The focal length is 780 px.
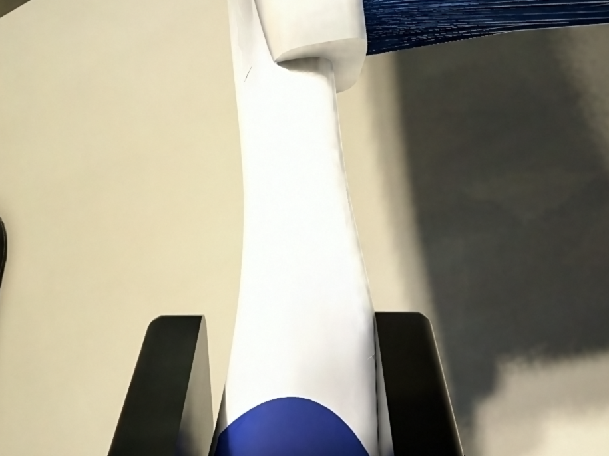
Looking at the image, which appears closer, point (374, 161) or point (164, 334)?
point (164, 334)

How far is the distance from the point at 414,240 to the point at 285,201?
0.390 feet

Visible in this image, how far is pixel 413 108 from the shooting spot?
0.734ft

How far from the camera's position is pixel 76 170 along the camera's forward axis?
10.81 inches

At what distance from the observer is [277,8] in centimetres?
8.6

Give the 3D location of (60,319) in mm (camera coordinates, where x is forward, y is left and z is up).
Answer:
(242, 76, -29)

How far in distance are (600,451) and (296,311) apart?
103mm

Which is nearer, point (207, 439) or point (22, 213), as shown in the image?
point (207, 439)

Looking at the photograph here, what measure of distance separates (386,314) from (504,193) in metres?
0.119

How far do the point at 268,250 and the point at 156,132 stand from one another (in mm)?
189

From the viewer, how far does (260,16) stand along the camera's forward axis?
0.091 metres

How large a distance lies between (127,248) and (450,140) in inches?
4.16

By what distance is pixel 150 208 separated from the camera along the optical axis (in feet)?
0.819

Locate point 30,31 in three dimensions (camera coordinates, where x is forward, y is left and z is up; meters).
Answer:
(0.333, 0.117, 0.084)

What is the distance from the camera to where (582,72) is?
20.6 centimetres

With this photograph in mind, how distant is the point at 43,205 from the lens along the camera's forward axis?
0.895 feet

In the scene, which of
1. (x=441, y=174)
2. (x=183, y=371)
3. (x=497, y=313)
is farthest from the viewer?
(x=441, y=174)

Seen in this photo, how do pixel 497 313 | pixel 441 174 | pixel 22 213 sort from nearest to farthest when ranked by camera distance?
pixel 497 313 < pixel 441 174 < pixel 22 213

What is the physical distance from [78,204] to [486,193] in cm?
14.0

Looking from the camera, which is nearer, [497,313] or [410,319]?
[410,319]

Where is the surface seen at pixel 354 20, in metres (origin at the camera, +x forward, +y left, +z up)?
(0.087, -0.006, 0.023)

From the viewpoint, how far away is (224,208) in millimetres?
236

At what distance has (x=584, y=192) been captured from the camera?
0.189 metres
